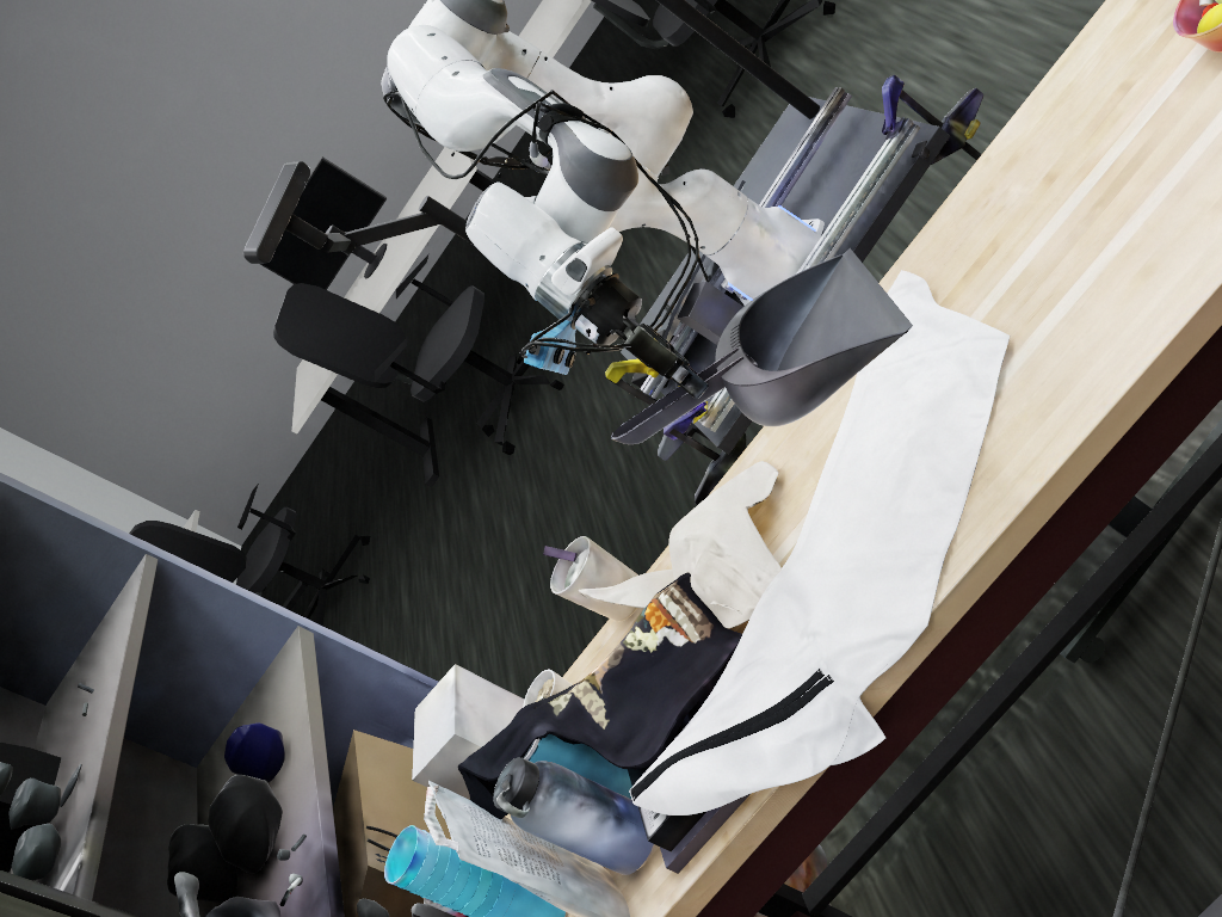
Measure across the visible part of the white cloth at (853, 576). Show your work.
Actual span ≈ 65.5 cm
Edges: (739, 798), (985, 323)
Span in the image = √((985 - 739)² + (798 - 323)²) = 535 px
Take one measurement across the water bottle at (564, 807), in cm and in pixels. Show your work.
Actual span ≈ 22.1 cm
Edges: (498, 778), (653, 848)
Span in the image = √((653 - 498)² + (848 - 778)²) = 170 px
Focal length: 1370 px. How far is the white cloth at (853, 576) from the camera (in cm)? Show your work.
Distance = focal length × actual span / span in the image = 1370 × 65.5 / 535 = 167.7 cm
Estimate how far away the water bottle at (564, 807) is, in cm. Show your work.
Distance = focal length × actual span / span in the image = 1370 × 22.1 / 170 = 178.1 cm
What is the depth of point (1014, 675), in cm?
233.3
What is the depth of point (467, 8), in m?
1.82
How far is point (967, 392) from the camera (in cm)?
168.4
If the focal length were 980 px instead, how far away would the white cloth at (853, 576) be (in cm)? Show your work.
Distance = focal length × actual span / span in the image = 980 × 65.5 / 535 = 120.0 cm
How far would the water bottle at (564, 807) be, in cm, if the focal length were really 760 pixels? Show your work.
Distance = focal length × actual span / span in the image = 760 × 22.1 / 170 = 98.8 cm
